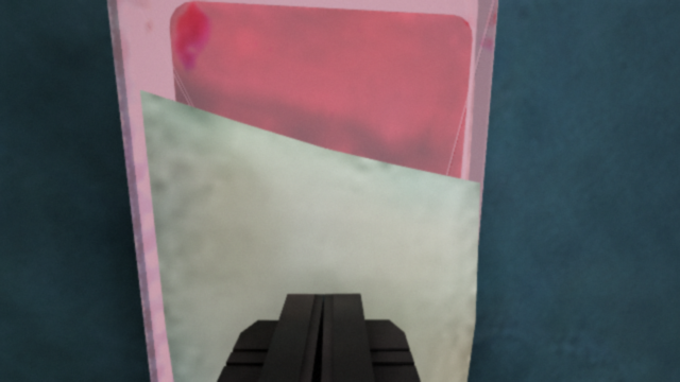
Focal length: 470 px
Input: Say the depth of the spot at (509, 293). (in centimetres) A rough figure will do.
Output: 15
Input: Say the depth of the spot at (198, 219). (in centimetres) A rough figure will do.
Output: 10
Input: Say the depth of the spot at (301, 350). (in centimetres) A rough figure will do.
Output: 7
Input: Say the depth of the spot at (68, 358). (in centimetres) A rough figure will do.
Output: 12
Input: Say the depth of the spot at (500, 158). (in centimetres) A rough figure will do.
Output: 14
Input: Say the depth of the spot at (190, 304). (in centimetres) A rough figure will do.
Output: 10
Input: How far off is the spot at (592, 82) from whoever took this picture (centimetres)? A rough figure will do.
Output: 14
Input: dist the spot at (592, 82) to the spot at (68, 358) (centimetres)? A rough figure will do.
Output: 16
